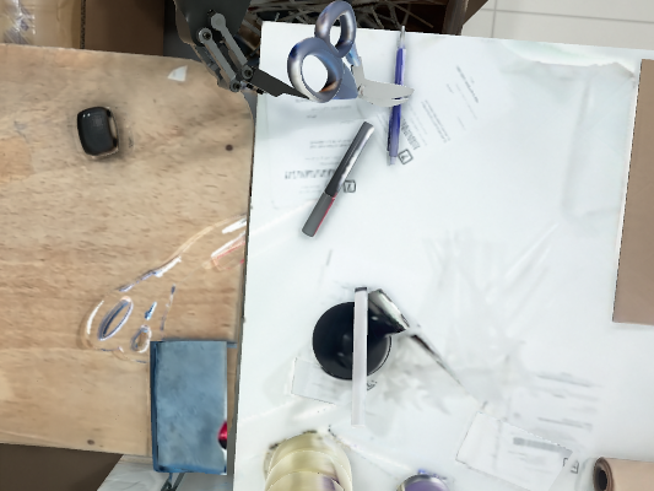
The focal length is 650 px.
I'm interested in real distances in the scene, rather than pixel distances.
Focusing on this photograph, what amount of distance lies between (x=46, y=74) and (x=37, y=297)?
0.815 ft

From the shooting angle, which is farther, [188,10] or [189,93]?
[189,93]

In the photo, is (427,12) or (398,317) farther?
(427,12)

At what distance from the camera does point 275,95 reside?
1.651ft

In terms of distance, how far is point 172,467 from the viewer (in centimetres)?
74.0

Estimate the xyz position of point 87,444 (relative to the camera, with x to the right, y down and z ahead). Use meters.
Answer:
(-0.278, 0.232, 0.750)

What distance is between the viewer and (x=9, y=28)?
1041 mm

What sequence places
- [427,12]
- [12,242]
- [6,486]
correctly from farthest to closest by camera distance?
[427,12] → [6,486] → [12,242]

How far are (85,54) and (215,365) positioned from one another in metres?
0.37

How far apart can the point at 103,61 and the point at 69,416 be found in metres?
0.40

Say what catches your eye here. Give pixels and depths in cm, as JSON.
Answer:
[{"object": "blue pen", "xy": [394, 127], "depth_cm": 69.5}, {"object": "phone stand", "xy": [349, 347], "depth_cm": 72.6}, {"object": "small black case", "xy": [92, 119], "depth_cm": 68.7}, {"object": "dark grey marker", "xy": [336, 185], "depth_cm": 69.7}, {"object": "blue-handled scissors", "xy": [336, 68], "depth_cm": 54.5}, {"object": "flat blue slab", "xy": [180, 410], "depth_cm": 73.0}]

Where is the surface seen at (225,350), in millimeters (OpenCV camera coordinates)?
(-114, 117, 726)

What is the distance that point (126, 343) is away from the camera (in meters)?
0.74

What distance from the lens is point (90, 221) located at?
721mm

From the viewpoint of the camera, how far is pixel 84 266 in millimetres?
726

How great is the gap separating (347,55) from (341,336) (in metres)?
0.31

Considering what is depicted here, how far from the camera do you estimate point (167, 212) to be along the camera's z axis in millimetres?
720

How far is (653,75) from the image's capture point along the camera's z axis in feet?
2.28
